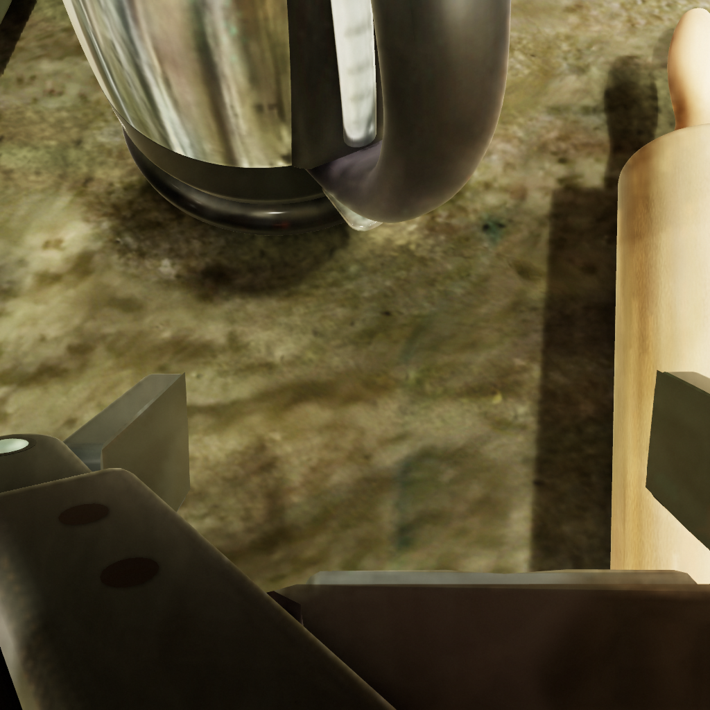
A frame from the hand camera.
<question>the spot at pixel (55, 412) vs the spot at pixel (95, 110), which is further away
Reply in plain English.</question>
<answer>Looks like the spot at pixel (95, 110).</answer>
<question>Judging by depth only, is the spot at pixel (681, 532) nearer to the viewer than the spot at pixel (541, 70)? (yes/no)</question>
<answer>Yes</answer>
<question>As seen in the photo, which lies farther from the camera: the spot at pixel (247, 471) or the spot at pixel (411, 605)? Reply in plain English.</question>
<answer>The more distant is the spot at pixel (247, 471).</answer>
<question>Depth of the spot at pixel (620, 299) from the viewer? Reply in plain English.</question>
<answer>0.255 m.</answer>
<question>what is distance between the spot at pixel (247, 471) and the spot at pixel (620, 299)
Reply in plain English.</question>
<answer>Close to 0.164 m.</answer>
<question>So how far is the spot at pixel (411, 605) from the spot at pixel (55, 412)? Reply in plain English.</question>
<answer>About 0.266 m, straight-line.</answer>
